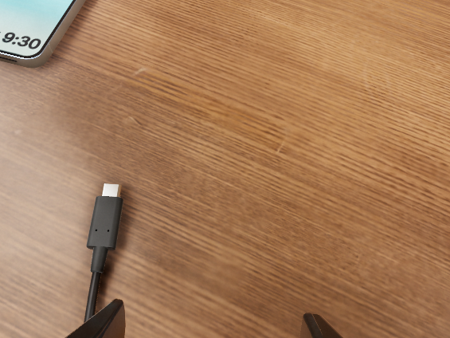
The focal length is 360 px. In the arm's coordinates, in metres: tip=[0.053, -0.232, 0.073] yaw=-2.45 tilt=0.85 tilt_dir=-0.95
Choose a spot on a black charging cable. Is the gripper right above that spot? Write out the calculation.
Black charging cable: pixel (93, 288)
Going straight down, the gripper lands at: (202, 336)
Offset right in the picture ~ -0.044 m
Offset up in the picture ~ 0.014 m
Picture right, in the arm's axes = (cos(yaw), sin(yaw)) = (cos(-2.45), sin(-2.45)) = (-0.770, -0.638)
Picture up, in the arm's axes = (-sin(yaw), cos(yaw)) = (0.638, -0.770)
Move = offset right * picture right + offset up * picture up = -0.044 * (-0.770, -0.638) + 0.014 * (0.638, -0.770) = (0.043, 0.017) m
Target = tip + move = (0.053, -0.232) + (0.043, 0.017) = (0.096, -0.215) m
Length of the move = sqrt(0.043**2 + 0.017**2) = 0.046 m
Lined up (within 0.02 m)? 0.046 >= 0.02, so no
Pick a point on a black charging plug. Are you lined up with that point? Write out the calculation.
Black charging plug: pixel (108, 232)
Going straight down, the gripper lands at: (202, 336)
Offset right in the picture ~ -0.041 m
Offset up in the picture ~ 0.037 m
Picture right, in the arm's axes = (cos(yaw), sin(yaw)) = (cos(-2.45), sin(-2.45)) = (-0.770, -0.638)
Picture up, in the arm's axes = (-sin(yaw), cos(yaw)) = (0.638, -0.770)
Move = offset right * picture right + offset up * picture up = -0.041 * (-0.770, -0.638) + 0.037 * (0.638, -0.770) = (0.055, -0.002) m
Target = tip + move = (0.053, -0.232) + (0.055, -0.002) = (0.108, -0.234) m
Length of the move = sqrt(0.055**2 + (-0.002)**2) = 0.055 m
Lined up (within 0.02 m)? 0.055 >= 0.02, so no
